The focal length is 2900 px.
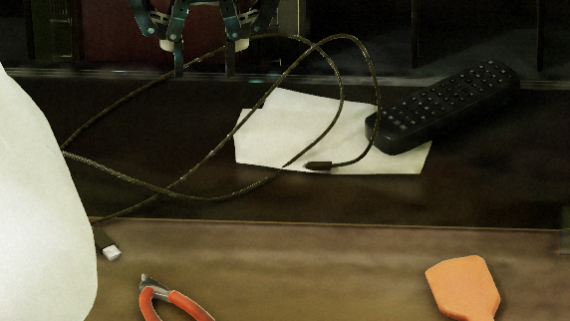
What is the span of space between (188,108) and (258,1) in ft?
1.166

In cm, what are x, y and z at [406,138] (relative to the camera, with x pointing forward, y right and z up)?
(266.6, 11.1, 2.1)

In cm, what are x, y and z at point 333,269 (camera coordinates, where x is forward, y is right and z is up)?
(254.4, 4.2, -9.6)

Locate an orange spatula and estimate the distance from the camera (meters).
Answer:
(456, 297), 2.492 meters

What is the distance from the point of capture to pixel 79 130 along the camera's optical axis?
271.4 cm

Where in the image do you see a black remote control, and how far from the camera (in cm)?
(476, 88), 271.8 cm

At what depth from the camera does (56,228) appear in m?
1.906

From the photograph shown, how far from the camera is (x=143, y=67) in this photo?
2795 mm

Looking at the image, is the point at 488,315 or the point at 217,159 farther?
the point at 217,159

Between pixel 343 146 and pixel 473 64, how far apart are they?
0.593ft

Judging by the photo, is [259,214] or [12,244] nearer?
[12,244]

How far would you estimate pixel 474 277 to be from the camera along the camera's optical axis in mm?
2513

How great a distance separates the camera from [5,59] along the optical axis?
281.0cm

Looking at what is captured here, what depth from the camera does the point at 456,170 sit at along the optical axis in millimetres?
2658

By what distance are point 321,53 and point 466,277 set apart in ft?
0.992

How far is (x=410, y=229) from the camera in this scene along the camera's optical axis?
101.87 inches

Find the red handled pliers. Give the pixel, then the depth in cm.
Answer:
(199, 314), 248.3 cm

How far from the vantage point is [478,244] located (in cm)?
256.9

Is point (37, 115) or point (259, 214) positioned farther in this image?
point (259, 214)

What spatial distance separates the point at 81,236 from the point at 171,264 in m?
0.633

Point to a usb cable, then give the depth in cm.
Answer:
[111, 248], 256.4 cm
